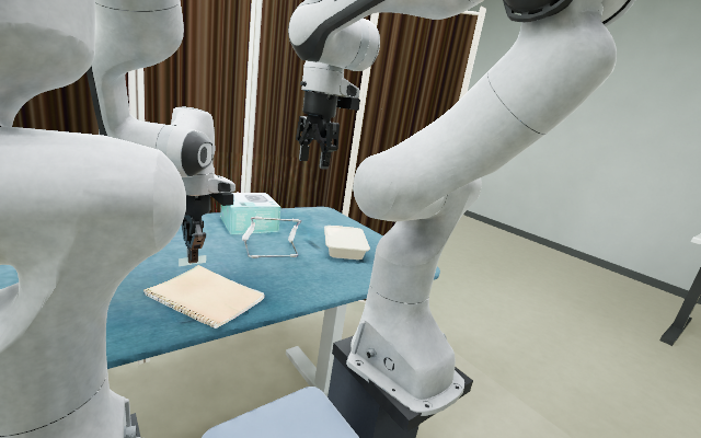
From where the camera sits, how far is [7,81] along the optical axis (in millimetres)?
265

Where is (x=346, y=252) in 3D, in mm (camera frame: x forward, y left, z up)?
(1101, 12, -105)

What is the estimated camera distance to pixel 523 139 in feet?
1.428

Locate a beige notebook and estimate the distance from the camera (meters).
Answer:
(209, 294), 0.805 meters

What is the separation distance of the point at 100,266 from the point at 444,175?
0.399 metres

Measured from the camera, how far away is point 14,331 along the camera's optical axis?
0.270 meters

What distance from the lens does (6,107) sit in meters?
0.289

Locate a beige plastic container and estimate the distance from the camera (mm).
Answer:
(338,252), 1099 mm

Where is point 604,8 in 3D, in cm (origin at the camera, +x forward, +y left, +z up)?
(39.6, -28.5, 23.7)

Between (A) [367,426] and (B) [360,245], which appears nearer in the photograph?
(A) [367,426]

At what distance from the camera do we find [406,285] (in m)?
0.585

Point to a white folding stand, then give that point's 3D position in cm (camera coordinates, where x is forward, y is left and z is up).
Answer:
(292, 255), at (106.7, 17.4, -11.1)

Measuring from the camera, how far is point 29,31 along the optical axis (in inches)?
9.75

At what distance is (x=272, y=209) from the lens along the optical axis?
121.4 centimetres

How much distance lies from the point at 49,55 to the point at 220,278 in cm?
66.9

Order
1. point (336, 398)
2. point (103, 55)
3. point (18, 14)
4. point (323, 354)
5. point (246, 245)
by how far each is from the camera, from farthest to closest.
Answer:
point (323, 354) → point (246, 245) → point (336, 398) → point (103, 55) → point (18, 14)

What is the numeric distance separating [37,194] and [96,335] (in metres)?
0.152

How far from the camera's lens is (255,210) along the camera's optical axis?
1.186m

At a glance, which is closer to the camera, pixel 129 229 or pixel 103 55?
pixel 129 229

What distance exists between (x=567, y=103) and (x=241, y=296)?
72.0 centimetres
